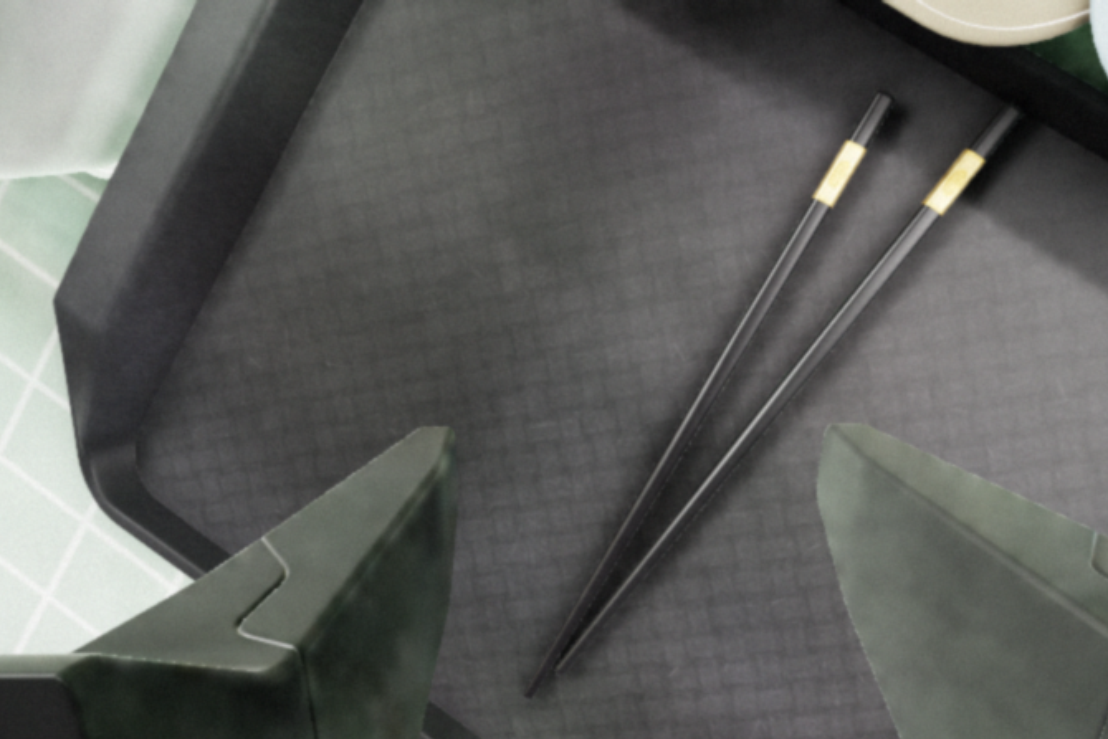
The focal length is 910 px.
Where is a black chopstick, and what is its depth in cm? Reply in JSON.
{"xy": [845, 314], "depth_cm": 28.8}
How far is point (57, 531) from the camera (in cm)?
37.7
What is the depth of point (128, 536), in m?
0.370
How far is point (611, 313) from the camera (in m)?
0.311
